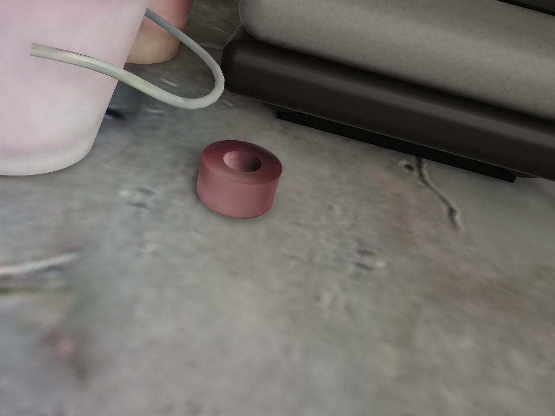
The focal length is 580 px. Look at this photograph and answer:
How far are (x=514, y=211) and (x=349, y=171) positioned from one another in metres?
0.215

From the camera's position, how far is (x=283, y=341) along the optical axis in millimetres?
475

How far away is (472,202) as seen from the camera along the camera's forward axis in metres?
0.728

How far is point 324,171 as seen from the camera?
71.0 centimetres

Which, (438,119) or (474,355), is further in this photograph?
(438,119)

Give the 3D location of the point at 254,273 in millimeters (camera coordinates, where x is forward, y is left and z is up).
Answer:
(533, 21, -60)

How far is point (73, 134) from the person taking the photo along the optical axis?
1.885ft

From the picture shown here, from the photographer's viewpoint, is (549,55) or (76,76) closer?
(76,76)

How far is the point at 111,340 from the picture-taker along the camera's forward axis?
0.437m

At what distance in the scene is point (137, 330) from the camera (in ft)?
1.480

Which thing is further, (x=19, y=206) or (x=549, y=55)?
(x=549, y=55)

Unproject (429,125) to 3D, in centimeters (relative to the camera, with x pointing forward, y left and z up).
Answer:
(67.6, -17.7, 9.6)

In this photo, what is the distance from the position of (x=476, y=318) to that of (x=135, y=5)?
1.413 ft

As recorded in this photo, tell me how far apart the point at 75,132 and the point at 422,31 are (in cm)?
38.0

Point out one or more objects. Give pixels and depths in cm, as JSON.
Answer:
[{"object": "red roll", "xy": [226, 179], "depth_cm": 56.6}]

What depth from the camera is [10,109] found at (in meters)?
0.520

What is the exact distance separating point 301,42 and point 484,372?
396 mm

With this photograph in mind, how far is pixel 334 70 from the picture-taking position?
66.9cm
